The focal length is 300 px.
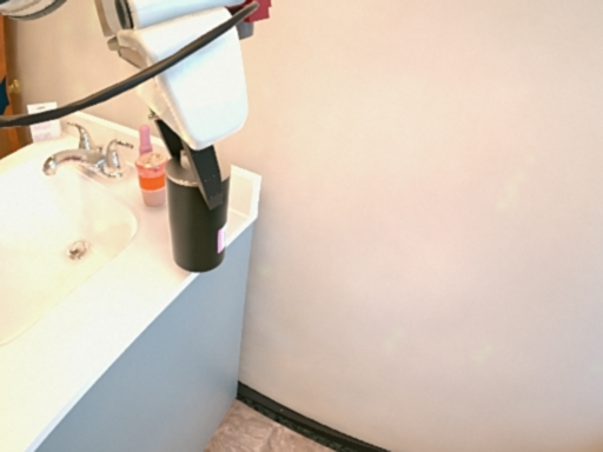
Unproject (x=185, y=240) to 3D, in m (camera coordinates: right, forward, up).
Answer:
(-0.116, 0.289, -0.015)

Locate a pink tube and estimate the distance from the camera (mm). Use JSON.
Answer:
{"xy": [144, 146], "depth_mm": 398}

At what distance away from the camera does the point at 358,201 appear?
1.270 ft

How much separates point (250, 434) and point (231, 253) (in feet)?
2.640

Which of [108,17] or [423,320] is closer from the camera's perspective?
[108,17]

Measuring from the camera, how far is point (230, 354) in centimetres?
65.0

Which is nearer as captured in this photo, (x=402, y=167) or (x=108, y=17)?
(x=108, y=17)

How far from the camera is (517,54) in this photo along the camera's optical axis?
21.6 centimetres

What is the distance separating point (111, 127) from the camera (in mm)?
484

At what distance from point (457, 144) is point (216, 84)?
0.876 ft

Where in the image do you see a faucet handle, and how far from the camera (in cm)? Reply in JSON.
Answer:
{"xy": [116, 155], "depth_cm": 43.4}

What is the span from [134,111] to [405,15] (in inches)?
18.62

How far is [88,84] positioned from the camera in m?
0.494

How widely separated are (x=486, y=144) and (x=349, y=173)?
171mm

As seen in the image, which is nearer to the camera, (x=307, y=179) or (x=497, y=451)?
(x=307, y=179)

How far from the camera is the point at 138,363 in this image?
0.292 metres

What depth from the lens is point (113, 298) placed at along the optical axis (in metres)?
0.283

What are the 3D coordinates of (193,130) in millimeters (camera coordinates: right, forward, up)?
(-55, 143, 49)

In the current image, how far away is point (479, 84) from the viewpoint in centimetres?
25.1
